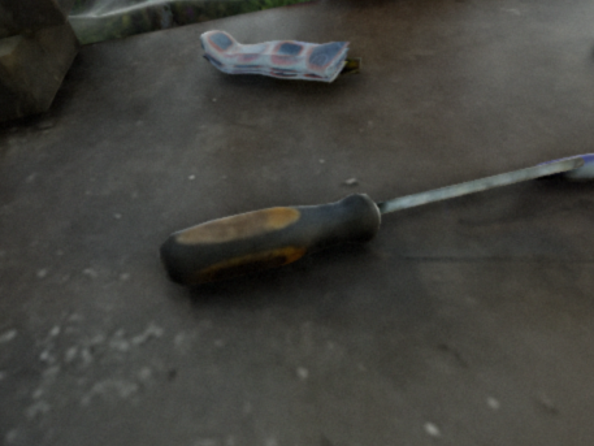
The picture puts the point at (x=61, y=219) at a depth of 0.17 m.
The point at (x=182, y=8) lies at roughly 1.03 m from the camera.
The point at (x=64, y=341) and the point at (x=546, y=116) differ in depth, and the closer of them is the point at (x=64, y=341).
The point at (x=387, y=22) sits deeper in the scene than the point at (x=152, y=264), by 0.17 m.
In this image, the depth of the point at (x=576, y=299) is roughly 0.13 m.
